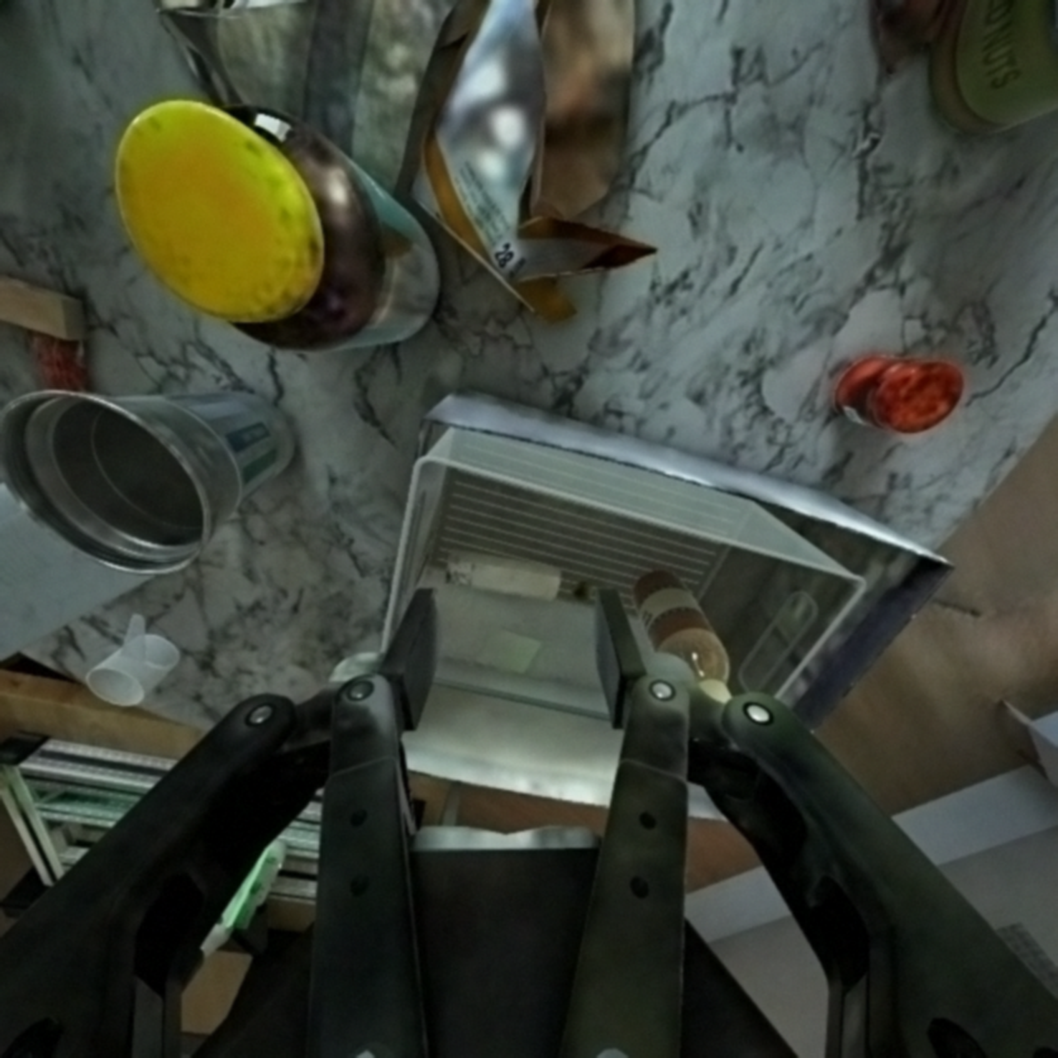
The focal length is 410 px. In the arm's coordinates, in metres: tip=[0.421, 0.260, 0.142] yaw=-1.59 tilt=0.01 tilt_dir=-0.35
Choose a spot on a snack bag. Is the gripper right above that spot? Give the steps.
Snack bag: pixel (551, 65)
Spot straight below the gripper: (523, 446)
Gap right in the picture ≈ 0.014 m
Gap up in the picture ≈ 0.196 m
Picture right, in the arm's axes = (cos(yaw), sin(yaw)) = (cos(-1.59), sin(-1.59)) = (-0.019, -1.000)
Picture up, in the arm's axes = (-sin(yaw), cos(yaw)) = (1.000, -0.019)
Move = gap right * picture right + gap up * picture up = 0.014 * (-0.019, -1.000) + 0.196 * (1.000, -0.019) = (0.196, -0.018) m
Goal = tip + move = (0.421, 0.260) + (0.196, -0.018) = (0.617, 0.242) m
Length of the move = sqrt(0.196^2 + (-0.018)^2) = 0.197 m
Lined up (within 0.02 m)? 0.197 >= 0.02, so no
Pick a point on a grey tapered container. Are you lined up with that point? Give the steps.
Grey tapered container: pixel (141, 505)
Spot straight below the gripper: (523, 446)
Gap right in the picture ≈ -0.238 m
Gap up in the picture ≈ -0.016 m
Picture right, in the arm's axes = (cos(yaw), sin(yaw)) = (cos(-1.59), sin(-1.59)) = (-0.019, -1.000)
Picture up, in the arm's axes = (-sin(yaw), cos(yaw)) = (1.000, -0.019)
Move = gap right * picture right + gap up * picture up = -0.238 * (-0.019, -1.000) + (-0.016) * (1.000, -0.019) = (-0.011, 0.238) m
Goal = tip + move = (0.421, 0.260) + (-0.011, 0.238) = (0.410, 0.498) m
Length of the move = sqrt((-0.011)^2 + 0.238^2) = 0.238 m
Lined up (within 0.02 m)? 0.238 >= 0.02, so no
